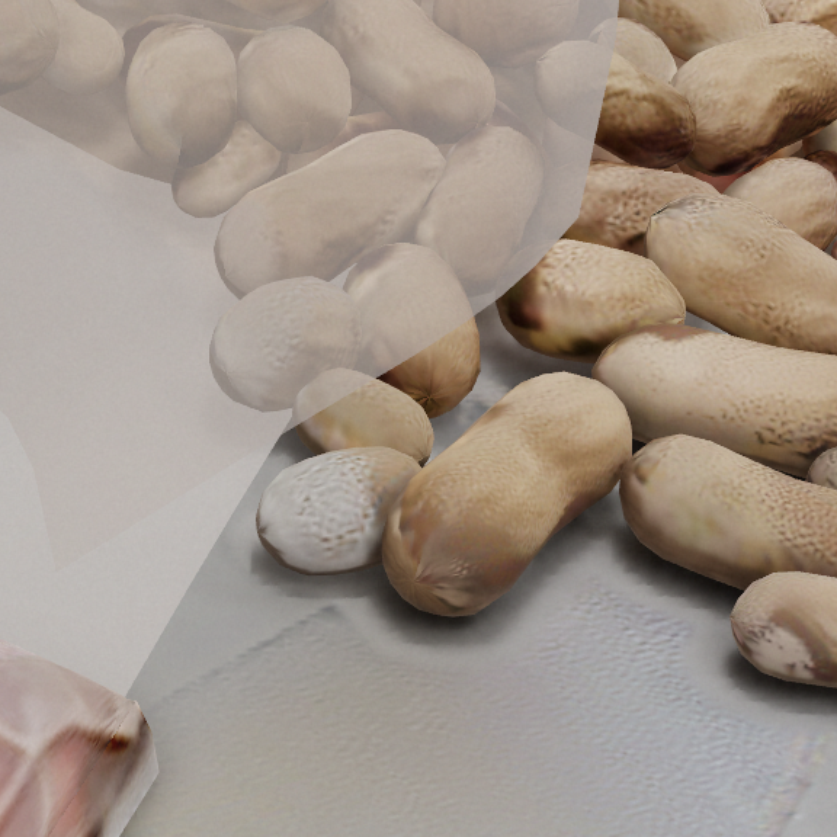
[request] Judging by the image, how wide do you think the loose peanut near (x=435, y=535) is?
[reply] 0.7 inches
